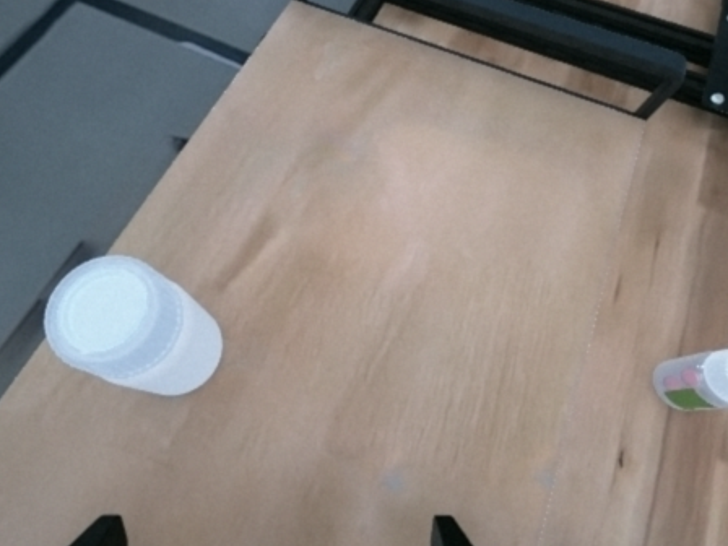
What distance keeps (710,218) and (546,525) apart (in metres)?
0.280

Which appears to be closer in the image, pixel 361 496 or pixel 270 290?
pixel 361 496

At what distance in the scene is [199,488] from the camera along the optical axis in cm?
15.1

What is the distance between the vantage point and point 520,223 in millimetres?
195

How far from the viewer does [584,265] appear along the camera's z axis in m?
0.190

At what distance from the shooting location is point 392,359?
0.560ft

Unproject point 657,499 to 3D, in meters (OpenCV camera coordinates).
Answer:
(0.188, 0.146, 0.300)

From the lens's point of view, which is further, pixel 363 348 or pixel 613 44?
pixel 613 44

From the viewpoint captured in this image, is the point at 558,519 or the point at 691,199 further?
the point at 691,199

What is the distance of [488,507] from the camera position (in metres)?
0.156

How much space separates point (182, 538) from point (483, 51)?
1.484 ft

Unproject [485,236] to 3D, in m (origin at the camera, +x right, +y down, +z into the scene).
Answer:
(0.052, -0.016, 0.192)

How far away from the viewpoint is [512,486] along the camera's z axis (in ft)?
0.521

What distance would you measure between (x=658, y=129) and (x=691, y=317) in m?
0.175

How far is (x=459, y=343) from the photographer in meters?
0.175

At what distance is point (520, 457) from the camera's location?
16.2 cm

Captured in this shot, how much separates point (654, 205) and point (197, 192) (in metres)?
0.368
